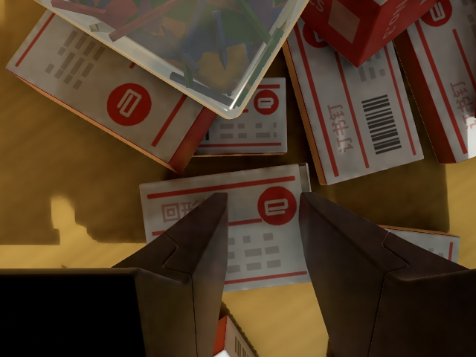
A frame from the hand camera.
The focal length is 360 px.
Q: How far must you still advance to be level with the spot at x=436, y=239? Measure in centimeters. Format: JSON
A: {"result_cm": 1.1}
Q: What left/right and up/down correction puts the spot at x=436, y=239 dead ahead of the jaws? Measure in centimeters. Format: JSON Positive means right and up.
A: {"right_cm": 6.4, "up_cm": -1.9}
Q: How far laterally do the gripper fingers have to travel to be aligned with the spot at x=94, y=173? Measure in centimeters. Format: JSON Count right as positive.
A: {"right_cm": -6.5}
